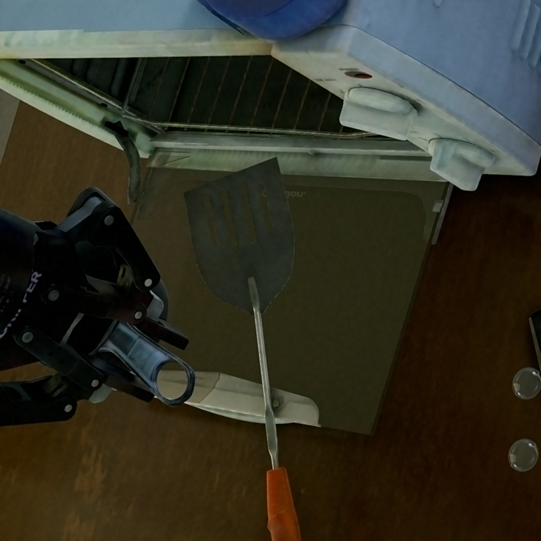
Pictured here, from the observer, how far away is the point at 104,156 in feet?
4.523

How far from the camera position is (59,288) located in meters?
0.907

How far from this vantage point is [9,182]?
145.0 cm

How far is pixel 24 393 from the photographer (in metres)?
0.943

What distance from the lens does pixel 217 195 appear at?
3.846 feet

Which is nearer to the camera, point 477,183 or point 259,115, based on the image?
point 477,183

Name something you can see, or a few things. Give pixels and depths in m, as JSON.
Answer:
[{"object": "slotted spatula", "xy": [261, 274], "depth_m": 1.159}]

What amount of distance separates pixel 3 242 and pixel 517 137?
324 millimetres

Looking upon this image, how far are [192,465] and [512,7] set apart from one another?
1.264 feet

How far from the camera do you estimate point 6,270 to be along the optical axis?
0.866 metres

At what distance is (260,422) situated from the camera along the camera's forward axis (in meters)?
1.168

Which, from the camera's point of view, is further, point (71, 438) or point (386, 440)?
point (71, 438)

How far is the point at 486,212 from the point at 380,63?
7.26 inches

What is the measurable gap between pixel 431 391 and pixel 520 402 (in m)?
0.067

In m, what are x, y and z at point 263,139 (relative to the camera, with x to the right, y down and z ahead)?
(-0.004, -0.088, 1.207)

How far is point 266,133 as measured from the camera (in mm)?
1224

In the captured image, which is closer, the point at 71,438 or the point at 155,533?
the point at 155,533

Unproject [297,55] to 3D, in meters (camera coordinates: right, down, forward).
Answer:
(0.015, -0.115, 0.964)
